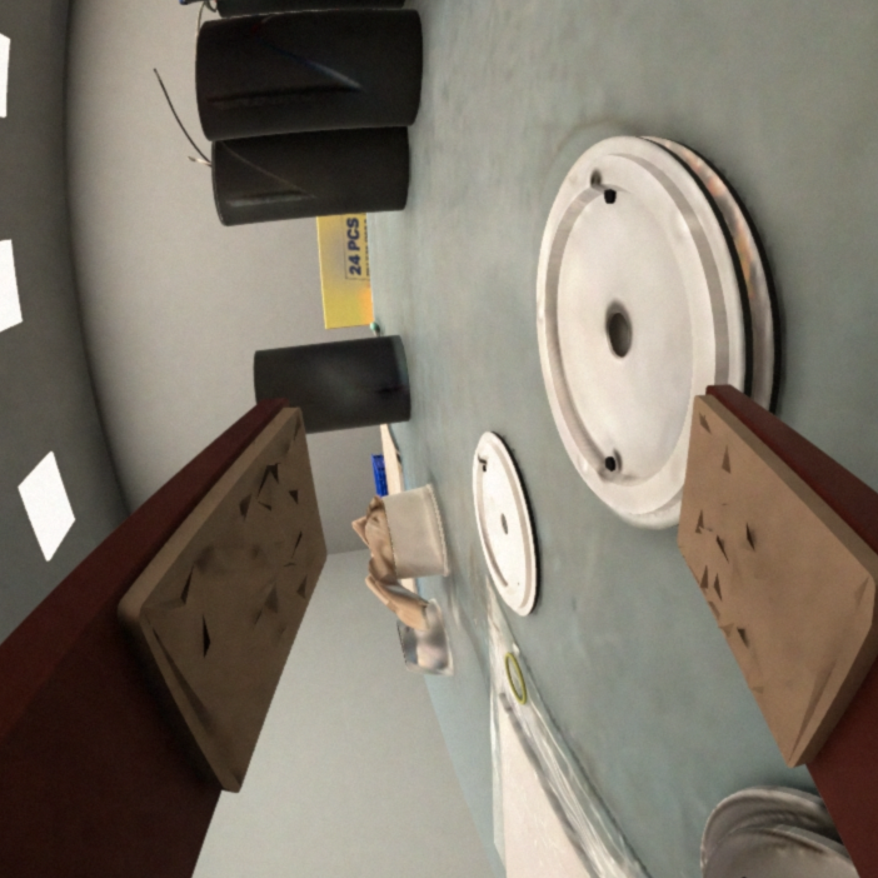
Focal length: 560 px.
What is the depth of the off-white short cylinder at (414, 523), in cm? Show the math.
Physical size ≈ 7.8 cm
Opposite edges: (408, 490), (425, 576)
Apparent size = √((425 - 408)² + (576 - 490)²) = 88 px
Depth = focal length × physical size / apparent size = 560 × 7.8 / 88 = 49.6 cm
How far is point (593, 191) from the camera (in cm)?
12.9
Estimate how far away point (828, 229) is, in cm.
7.6
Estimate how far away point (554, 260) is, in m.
0.16
